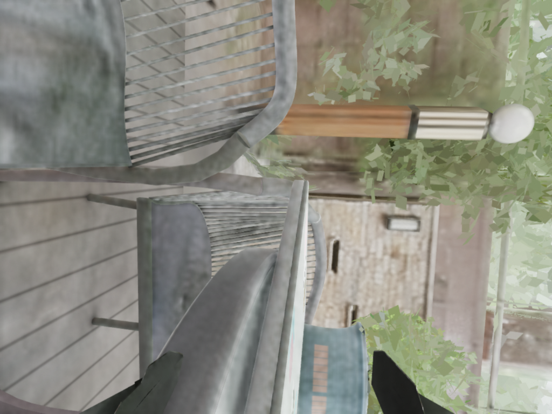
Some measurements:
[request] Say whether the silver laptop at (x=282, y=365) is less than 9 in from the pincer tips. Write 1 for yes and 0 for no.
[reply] 1
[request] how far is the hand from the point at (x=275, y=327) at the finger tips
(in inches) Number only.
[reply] 4.9
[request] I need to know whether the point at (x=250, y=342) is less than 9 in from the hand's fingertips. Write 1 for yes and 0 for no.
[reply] 1
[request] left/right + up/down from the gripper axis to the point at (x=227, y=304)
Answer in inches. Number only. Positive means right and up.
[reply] (-1.0, -1.4)
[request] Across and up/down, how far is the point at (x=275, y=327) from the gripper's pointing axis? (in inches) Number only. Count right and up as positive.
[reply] (0.1, -2.7)
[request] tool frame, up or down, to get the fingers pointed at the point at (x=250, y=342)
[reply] down
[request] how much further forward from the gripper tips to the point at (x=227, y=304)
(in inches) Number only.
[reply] 3.1
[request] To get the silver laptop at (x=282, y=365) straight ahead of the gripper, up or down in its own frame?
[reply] down
